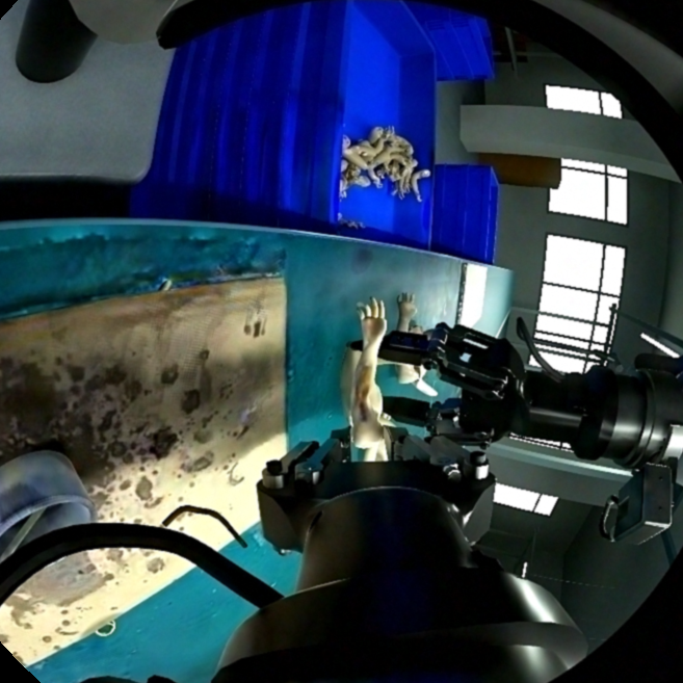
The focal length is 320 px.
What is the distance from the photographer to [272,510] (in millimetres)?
104

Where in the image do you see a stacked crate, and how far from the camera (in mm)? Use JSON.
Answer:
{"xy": [230, 152], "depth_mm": 431}

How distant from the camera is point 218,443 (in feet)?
0.508

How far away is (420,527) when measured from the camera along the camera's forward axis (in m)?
0.065

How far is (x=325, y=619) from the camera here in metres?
0.032

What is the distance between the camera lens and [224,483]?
162 mm

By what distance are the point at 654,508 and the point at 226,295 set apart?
0.850 feet

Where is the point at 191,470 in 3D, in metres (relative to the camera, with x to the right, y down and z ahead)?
(-0.074, 0.064, 0.141)

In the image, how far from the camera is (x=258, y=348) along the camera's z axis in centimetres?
17.0

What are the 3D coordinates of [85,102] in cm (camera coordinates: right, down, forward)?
(-40.3, -36.2, 29.1)

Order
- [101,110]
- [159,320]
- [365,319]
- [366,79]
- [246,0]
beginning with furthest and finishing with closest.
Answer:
[366,79] > [101,110] > [365,319] > [159,320] > [246,0]

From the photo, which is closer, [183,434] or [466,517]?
[466,517]

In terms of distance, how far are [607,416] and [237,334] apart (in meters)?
0.224

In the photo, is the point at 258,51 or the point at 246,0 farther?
the point at 258,51

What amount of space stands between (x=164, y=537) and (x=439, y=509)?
0.225ft

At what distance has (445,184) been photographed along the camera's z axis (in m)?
1.446

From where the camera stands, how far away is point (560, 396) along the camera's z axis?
0.178 m

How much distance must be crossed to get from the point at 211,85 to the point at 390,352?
585 mm
